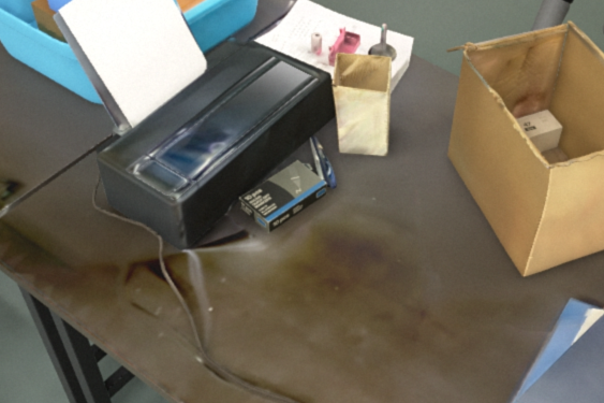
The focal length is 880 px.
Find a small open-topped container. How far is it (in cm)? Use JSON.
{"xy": [355, 121], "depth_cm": 160.5}
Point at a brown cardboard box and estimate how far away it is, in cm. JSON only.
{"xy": [520, 190], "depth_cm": 141.0}
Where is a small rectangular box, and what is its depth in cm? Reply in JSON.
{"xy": [296, 189], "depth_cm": 156.0}
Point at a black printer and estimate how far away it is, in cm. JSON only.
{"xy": [210, 142], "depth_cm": 149.1}
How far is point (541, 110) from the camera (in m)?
1.681
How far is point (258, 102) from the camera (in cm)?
156.1
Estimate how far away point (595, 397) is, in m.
1.284
